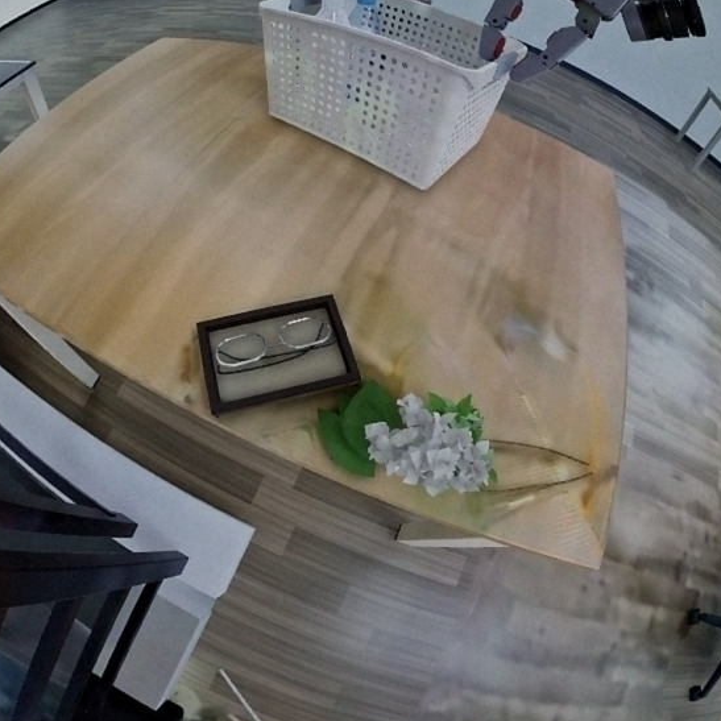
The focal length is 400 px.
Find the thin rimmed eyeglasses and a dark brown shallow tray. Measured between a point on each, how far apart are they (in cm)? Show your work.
Thin rimmed eyeglasses: pixel (306, 335), depth ≈ 39.8 cm
Dark brown shallow tray: pixel (285, 376), depth ≈ 39.1 cm
Gap in the image plane ≈ 4.5 cm
Depth gap = 39.8 - 39.1 = 0.7 cm
Straight-line distance = sqrt(gap in the image plane^2 + depth gap^2) = sqrt(4.5^2 + 0.7^2) = 4.6 cm
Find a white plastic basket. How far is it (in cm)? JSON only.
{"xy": [448, 116], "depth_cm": 42.8}
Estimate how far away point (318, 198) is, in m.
0.522
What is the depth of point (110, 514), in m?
0.726
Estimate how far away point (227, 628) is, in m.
0.865
